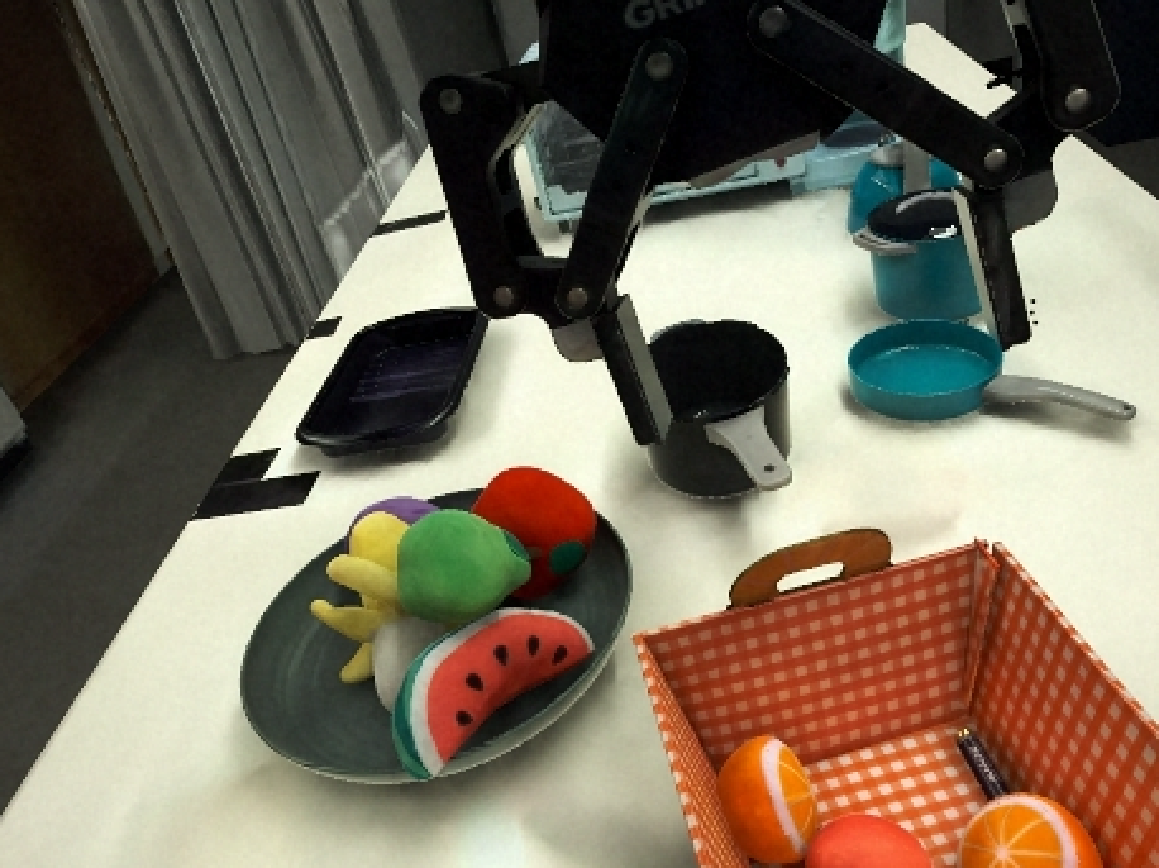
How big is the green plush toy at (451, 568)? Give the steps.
Real span ≈ 6.7 cm
Edge pixels: (399, 542), (505, 595)
Span in the image = √((505 - 399)² + (595 - 542)²) = 119 px
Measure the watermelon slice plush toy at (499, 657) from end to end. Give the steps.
Real span ≈ 12.0 cm
Edge pixels: (394, 740), (558, 612)
Span in the image = √((558 - 394)² + (740 - 612)²) = 208 px
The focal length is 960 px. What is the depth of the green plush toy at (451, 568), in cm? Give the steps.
Distance = focal length · real span / span in the image = 960 · 6.7 / 119 = 54.1 cm
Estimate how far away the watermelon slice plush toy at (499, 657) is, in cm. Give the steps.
Distance = focal length · real span / span in the image = 960 · 12.0 / 208 = 55.4 cm
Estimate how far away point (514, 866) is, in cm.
47.9
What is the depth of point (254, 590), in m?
0.72
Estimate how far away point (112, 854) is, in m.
0.54
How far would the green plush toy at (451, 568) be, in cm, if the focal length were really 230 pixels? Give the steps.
Distance = focal length · real span / span in the image = 230 · 6.7 / 119 = 12.9 cm
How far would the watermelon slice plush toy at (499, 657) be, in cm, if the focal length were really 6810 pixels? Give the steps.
Distance = focal length · real span / span in the image = 6810 · 12.0 / 208 = 392.9 cm
